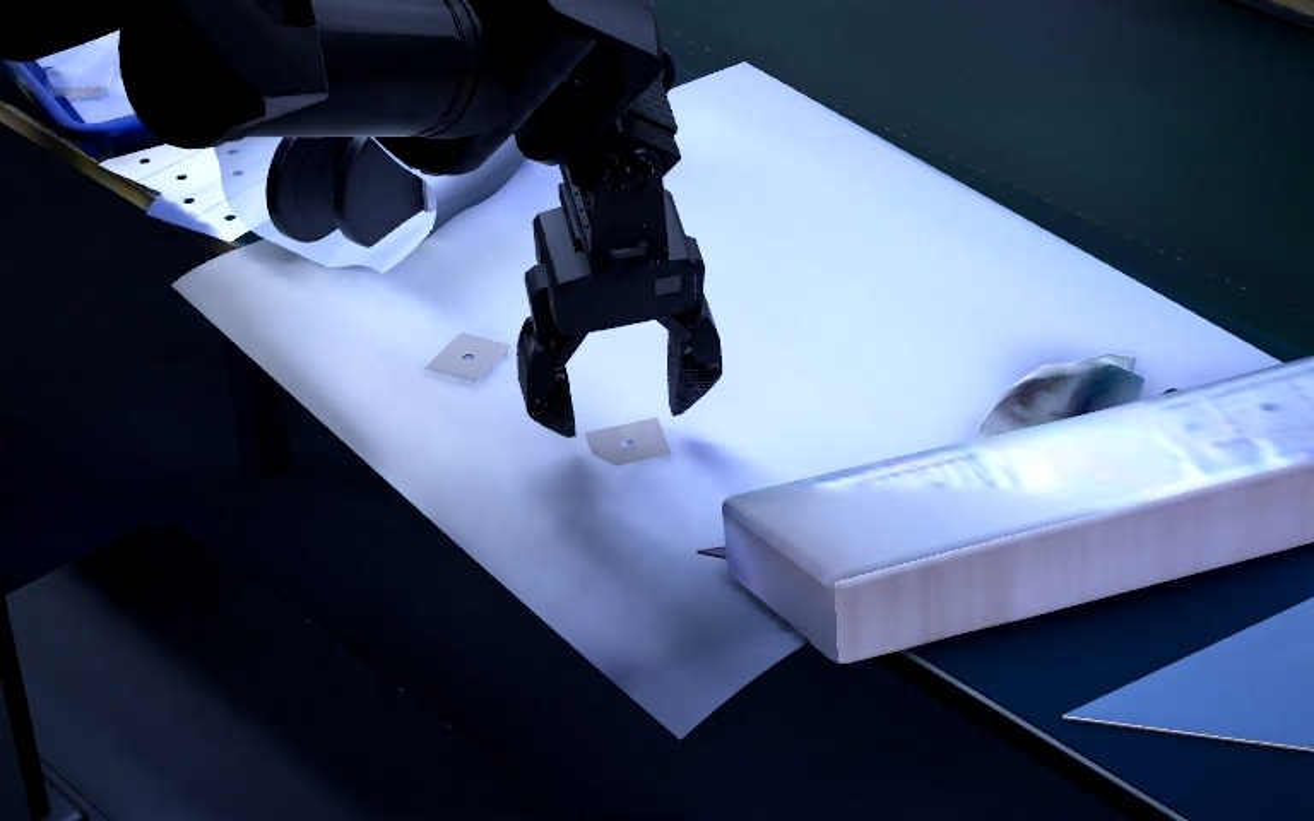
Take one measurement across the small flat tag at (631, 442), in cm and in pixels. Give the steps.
Real size ≈ 4.4 cm
Opposite edges: (591, 451), (663, 436)
Size in the image = √((663 − 591)² + (451 − 436)²) = 74 px
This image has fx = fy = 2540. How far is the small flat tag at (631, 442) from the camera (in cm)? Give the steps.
Distance = focal length × real size ÷ size in the image = 2540 × 4.4 ÷ 74 = 151.0 cm
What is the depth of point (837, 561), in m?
1.34
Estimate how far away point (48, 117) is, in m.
1.81
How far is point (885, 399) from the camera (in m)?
1.56
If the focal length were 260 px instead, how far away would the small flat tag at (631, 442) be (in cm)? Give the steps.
Distance = focal length × real size ÷ size in the image = 260 × 4.4 ÷ 74 = 15.5 cm
